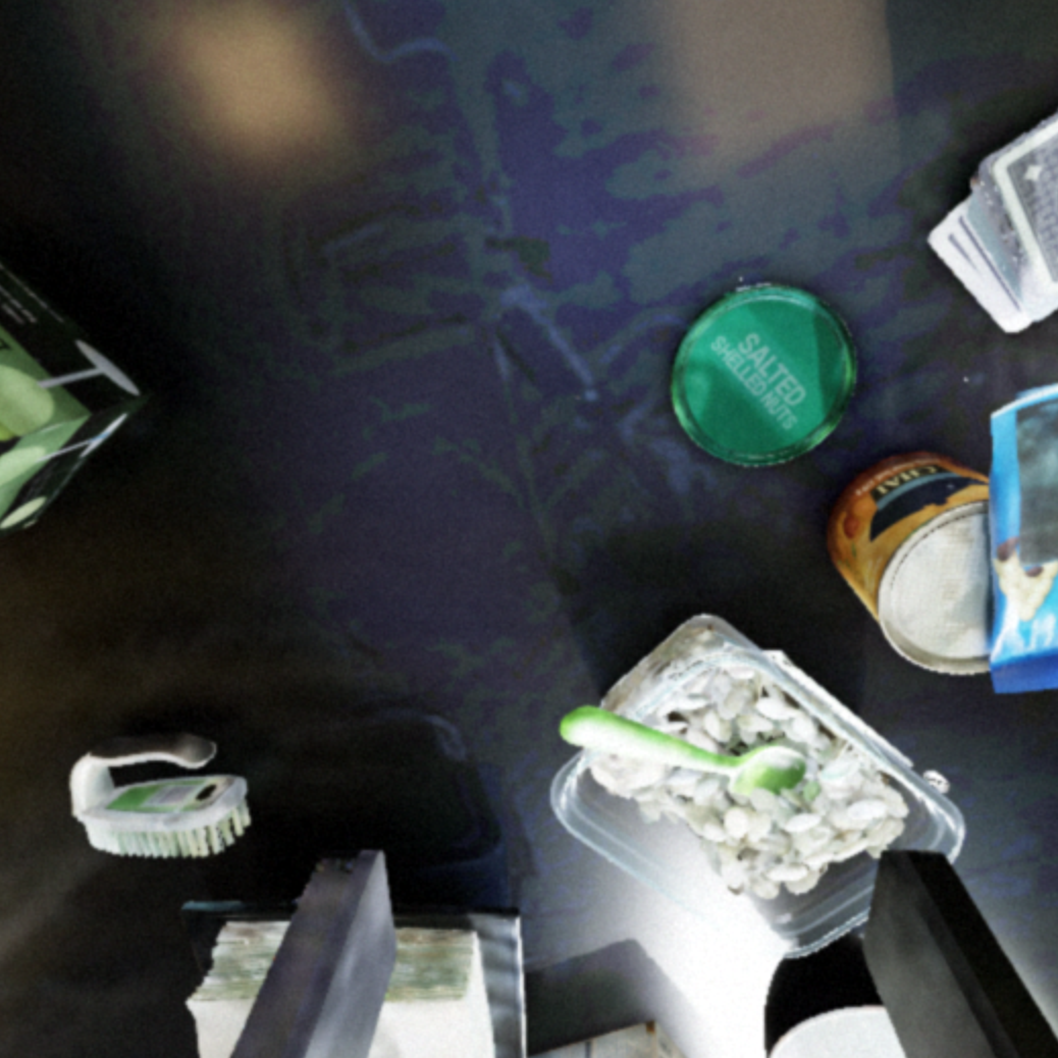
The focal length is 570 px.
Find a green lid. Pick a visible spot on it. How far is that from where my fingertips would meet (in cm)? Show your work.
Where the fingertips would meet: pixel (629, 847), depth ≈ 8.5 cm
Green lid: pixel (765, 390), depth ≈ 27.2 cm
Forward = object depth - fingertip depth = 27.2 - 8.5 = 18.7 cm
Right of the fingertips ≈ 8.0 cm
Down from the fingertips ≈ -9.2 cm
Total distance = √(forward² + right² + down²) = √(18.7² + 8.0² + (-9.2)²) = 22.3 cm
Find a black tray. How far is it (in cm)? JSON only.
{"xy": [441, 914], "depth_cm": 35.4}
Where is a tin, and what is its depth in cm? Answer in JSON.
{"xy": [902, 490], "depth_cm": 25.9}
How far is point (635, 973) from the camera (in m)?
0.429
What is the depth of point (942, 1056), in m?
0.063
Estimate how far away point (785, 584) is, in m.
0.314
